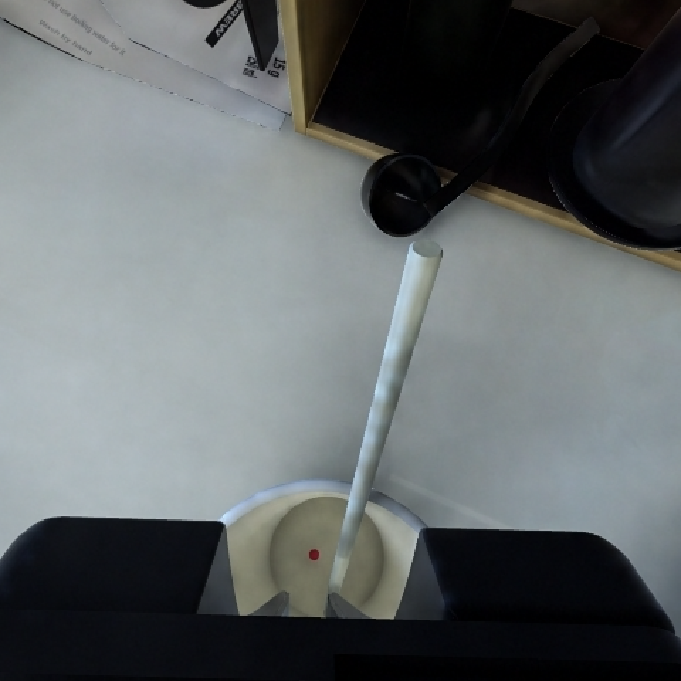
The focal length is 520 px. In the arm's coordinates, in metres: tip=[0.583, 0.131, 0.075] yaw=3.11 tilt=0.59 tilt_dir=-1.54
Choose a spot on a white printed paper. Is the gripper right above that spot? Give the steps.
White printed paper: at (87, 41)
Where the gripper would land: (317, 537)
Error right in the image: about -0.146 m
Error up in the image: about 0.277 m
Image right, in the arm's axes = (cos(yaw), sin(yaw)) = (cos(3.11), sin(3.11)) = (-1.000, 0.032)
Image up, in the arm's axes = (-sin(yaw), cos(yaw)) = (-0.032, -1.000)
Move = error right * image right + error up * image up = -0.146 * (-1.000, 0.032) + 0.277 * (-0.032, -1.000) = (0.137, -0.282) m
Goal = tip + move = (0.583, 0.131) + (0.137, -0.282) = (0.720, -0.151) m
Length of the move = sqrt(0.137^2 + (-0.282)^2) = 0.314 m
Lined up (within 0.02 m)? 0.314 >= 0.02, so no
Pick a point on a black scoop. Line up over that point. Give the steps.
Black scoop: at (410, 200)
Where the gripper would land: (317, 537)
Error right in the image: about 0.046 m
Error up in the image: about 0.176 m
Image right, in the arm's axes = (cos(yaw), sin(yaw)) = (cos(3.11), sin(3.11)) = (-1.000, 0.032)
Image up, in the arm's axes = (-sin(yaw), cos(yaw)) = (-0.032, -1.000)
Move = error right * image right + error up * image up = 0.046 * (-1.000, 0.032) + 0.176 * (-0.032, -1.000) = (-0.052, -0.175) m
Goal = tip + move = (0.583, 0.131) + (-0.052, -0.175) = (0.531, -0.044) m
Length of the move = sqrt((-0.052)^2 + (-0.175)^2) = 0.183 m
Lined up already (within 0.02 m)? 0.183 >= 0.02, so no
